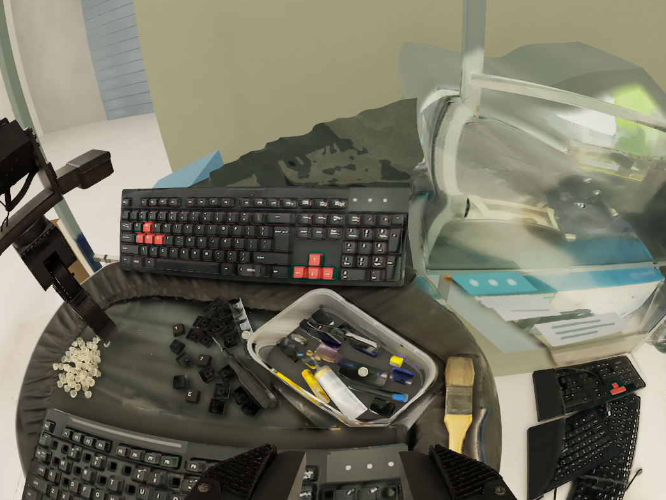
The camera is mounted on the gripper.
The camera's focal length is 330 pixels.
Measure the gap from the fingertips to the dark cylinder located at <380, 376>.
~17.8 cm.
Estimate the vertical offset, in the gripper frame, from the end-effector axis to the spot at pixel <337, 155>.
Up by 27.4 cm.
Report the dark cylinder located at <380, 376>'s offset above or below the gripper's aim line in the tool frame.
Down by 1.5 cm.
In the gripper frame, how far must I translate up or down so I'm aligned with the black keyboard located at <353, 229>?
Up by 14.8 cm.
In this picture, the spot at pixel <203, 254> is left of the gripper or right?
Left.
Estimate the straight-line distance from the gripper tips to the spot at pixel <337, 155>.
~43.6 cm.
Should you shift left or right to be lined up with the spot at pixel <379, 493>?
Right.
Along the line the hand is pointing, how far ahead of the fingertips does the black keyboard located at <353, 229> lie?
~25.6 cm.
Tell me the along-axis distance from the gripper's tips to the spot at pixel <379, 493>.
~8.1 cm.
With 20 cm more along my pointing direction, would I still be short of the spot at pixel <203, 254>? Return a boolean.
True
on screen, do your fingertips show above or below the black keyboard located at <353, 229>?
Below.
